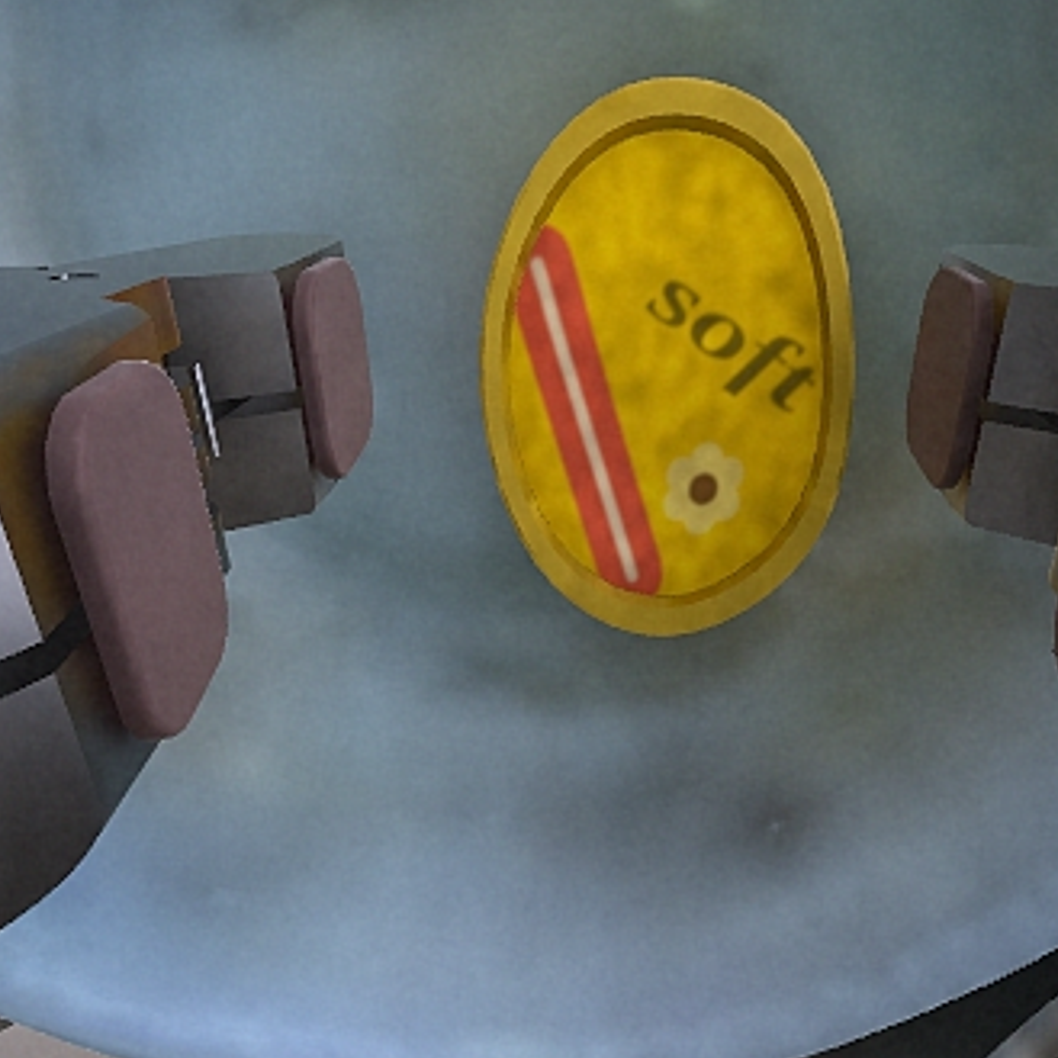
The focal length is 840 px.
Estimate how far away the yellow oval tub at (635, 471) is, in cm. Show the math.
Real span ≈ 9.9 cm
Opposite edges: (667, 77), (667, 636)
Span in the image = 636 - 77 = 559 px
Distance = focal length · real span / span in the image = 840 · 9.9 / 559 = 14.9 cm
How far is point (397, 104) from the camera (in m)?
0.186
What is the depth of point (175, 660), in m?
0.072
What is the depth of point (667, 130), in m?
0.149
